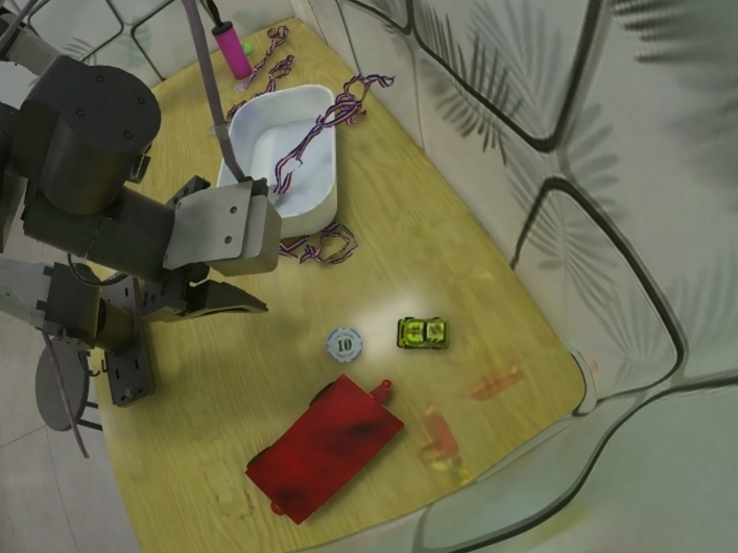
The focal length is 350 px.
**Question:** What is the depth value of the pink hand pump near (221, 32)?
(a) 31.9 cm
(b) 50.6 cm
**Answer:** b

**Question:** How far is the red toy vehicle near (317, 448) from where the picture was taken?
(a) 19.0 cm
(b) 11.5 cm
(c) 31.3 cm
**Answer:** c

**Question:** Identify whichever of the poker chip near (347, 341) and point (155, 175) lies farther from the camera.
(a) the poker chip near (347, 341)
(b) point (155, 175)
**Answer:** b

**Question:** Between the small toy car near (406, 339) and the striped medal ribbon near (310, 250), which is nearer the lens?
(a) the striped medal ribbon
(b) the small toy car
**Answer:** b

